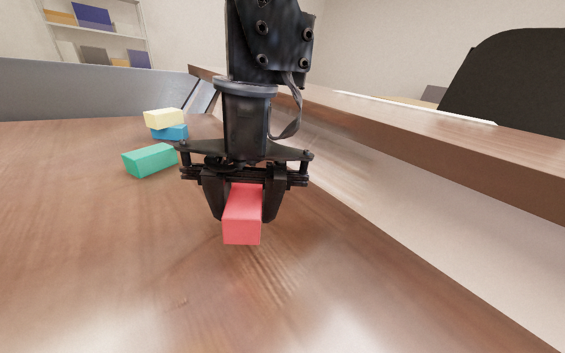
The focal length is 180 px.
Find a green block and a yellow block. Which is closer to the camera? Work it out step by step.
Green block: pixel (142, 157), depth ≈ 24.2 cm
Yellow block: pixel (172, 116), depth ≈ 35.0 cm
Comparison: 24.2 < 35.0
Closer: green block
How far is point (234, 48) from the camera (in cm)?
8.8
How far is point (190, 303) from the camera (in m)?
0.13
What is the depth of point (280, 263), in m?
0.17
